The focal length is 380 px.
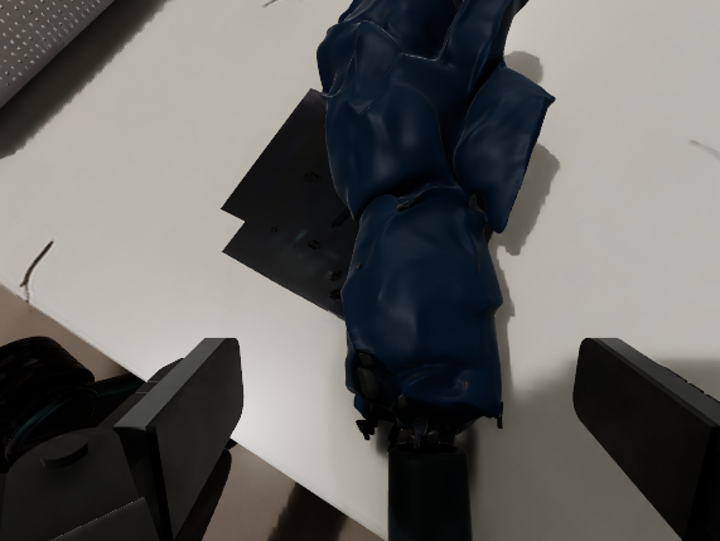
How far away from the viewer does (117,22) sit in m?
0.283

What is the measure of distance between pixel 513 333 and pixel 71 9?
35.6 cm

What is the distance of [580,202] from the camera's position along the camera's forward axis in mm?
223

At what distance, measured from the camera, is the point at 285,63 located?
26.5cm

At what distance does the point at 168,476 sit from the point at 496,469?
16.3cm

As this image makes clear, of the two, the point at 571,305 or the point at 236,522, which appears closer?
the point at 571,305

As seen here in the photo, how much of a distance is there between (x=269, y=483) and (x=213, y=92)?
33.62 inches

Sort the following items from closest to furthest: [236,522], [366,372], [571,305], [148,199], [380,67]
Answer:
[366,372], [380,67], [571,305], [148,199], [236,522]

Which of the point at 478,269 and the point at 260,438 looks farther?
the point at 260,438

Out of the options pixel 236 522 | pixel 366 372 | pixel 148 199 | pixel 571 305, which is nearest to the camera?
pixel 366 372

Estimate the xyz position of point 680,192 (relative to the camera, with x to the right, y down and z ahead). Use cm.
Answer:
(19.1, -4.7, 22.3)

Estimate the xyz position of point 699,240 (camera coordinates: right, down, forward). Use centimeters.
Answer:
(19.4, -1.7, 21.3)

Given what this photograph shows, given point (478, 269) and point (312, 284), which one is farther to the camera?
point (312, 284)

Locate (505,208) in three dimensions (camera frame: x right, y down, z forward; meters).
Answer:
(0.065, -0.028, 0.170)

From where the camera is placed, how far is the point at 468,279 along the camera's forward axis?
15.8 cm

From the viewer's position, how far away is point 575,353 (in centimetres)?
19.6

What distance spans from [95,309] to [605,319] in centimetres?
27.6

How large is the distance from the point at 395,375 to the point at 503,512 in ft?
0.291

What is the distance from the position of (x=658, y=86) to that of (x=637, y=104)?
0.022 m

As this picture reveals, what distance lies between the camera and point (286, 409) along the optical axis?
19.3 centimetres

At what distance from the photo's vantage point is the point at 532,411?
188 mm

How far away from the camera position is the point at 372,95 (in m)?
0.170

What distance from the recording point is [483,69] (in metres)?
0.178
